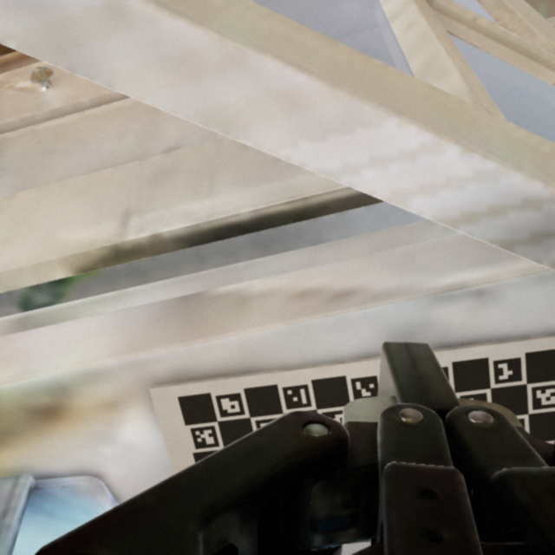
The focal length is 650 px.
[request] Could you tell me the side and height adjustment to line the gripper up with the surface at (x=330, y=48) (millimetres)?
[reply] 16 to the left, 82 up
[request] Starting from the current fingertip position, how should the arm move in the gripper frame to reach the surface at (x=258, y=39) (millimetres)?
[reply] 39 to the left, 84 up, 48 forward
[request] Where along the depth axis is the surface at (x=330, y=48), counting from the camera (millimetres)? Just the number.
[reply] 215
